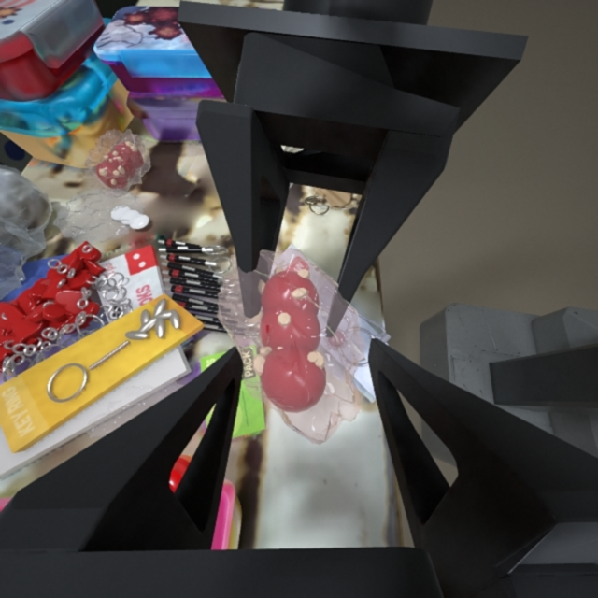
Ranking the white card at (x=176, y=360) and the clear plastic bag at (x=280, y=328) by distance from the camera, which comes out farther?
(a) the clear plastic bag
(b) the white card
b
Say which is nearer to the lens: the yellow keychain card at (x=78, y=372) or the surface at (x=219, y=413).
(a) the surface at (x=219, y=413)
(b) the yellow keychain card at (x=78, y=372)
a
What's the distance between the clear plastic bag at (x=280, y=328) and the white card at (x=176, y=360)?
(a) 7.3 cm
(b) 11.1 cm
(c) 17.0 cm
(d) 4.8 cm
c
